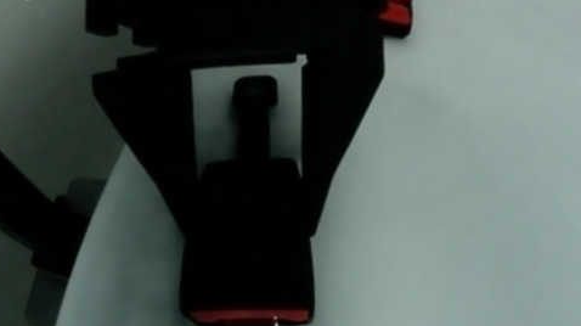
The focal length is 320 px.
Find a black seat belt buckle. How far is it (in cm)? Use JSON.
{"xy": [238, 263], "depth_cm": 11.0}
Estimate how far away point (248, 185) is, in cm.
13.4
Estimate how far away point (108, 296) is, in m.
0.138
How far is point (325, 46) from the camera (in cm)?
8.8
